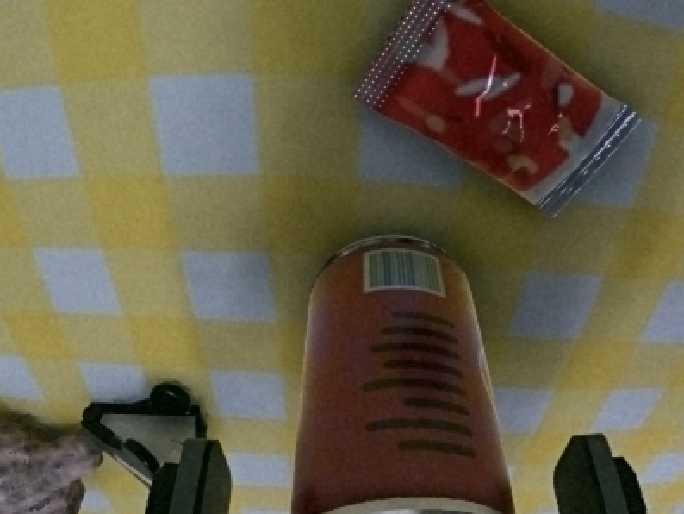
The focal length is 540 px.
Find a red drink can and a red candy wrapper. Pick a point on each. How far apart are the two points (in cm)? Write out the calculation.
Red drink can: pixel (424, 413), depth: about 10.8 cm
Red candy wrapper: pixel (453, 90), depth: about 11.0 cm
Difference in the image plane: about 6.9 cm
Depth difference = 11.0 - 10.8 = 0.2 cm
Distance = sqrt(difference in the image plane^2 + depth difference^2) = sqrt(6.9^2 + 0.2^2) = 6.9 cm
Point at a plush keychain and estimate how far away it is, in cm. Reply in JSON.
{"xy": [19, 488], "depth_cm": 20.2}
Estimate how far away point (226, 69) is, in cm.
12.3
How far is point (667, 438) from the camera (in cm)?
23.7
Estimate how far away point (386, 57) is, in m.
0.114
